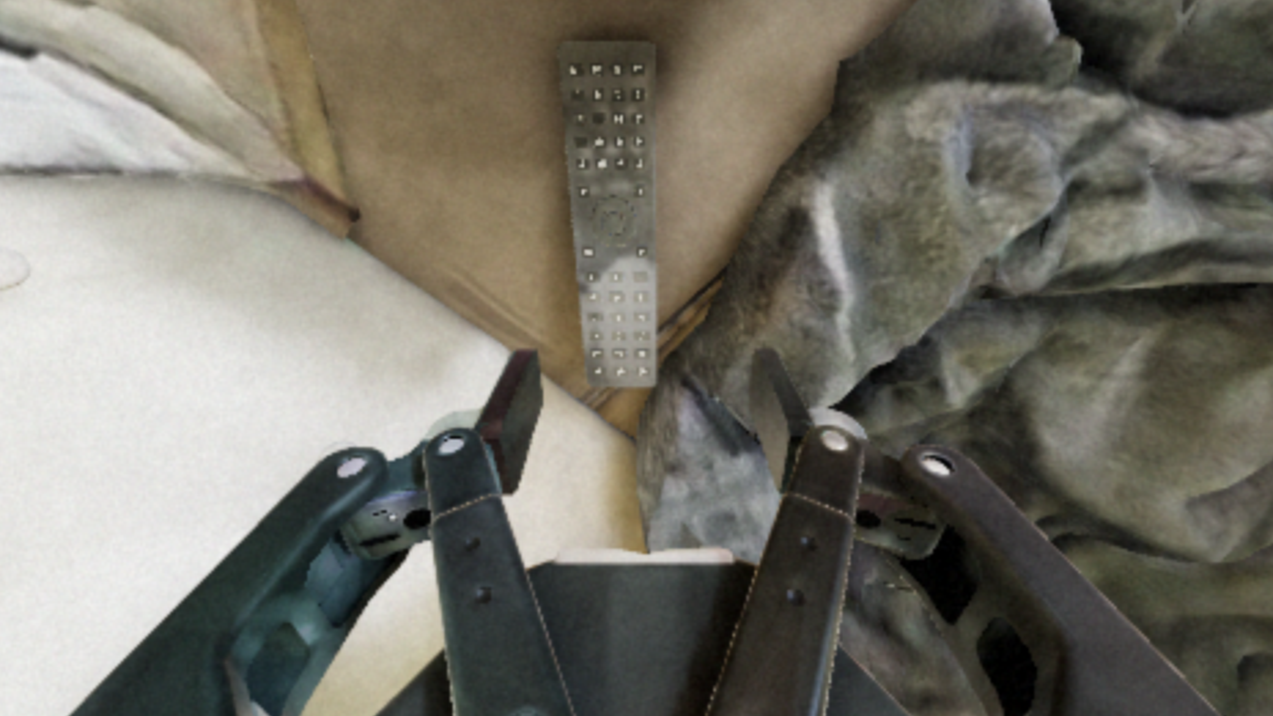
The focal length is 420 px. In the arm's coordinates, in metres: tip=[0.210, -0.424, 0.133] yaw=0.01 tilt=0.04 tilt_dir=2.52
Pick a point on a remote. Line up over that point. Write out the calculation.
Remote: at (602, 78)
Going straight down, the gripper lands at: (652, 265)
Offset right in the image ≈ -0.023 m
Offset up in the image ≈ 0.089 m
Image right, in the arm's axes = (cos(yaw), sin(yaw)) = (cos(0.01), sin(0.01)) = (1.000, 0.010)
Image up, in the arm's axes = (-sin(yaw), cos(yaw)) = (-0.010, 1.000)
Move = offset right * image right + offset up * image up = -0.023 * (1.000, 0.010) + 0.089 * (-0.010, 1.000) = (-0.024, 0.089) m
Goal = tip + move = (0.210, -0.424) + (-0.024, 0.089) = (0.186, -0.335) m
Length of the move = sqrt((-0.024)^2 + 0.089^2) = 0.092 m
Lined up already (within 0.02 m)? 0.092 >= 0.02, so no
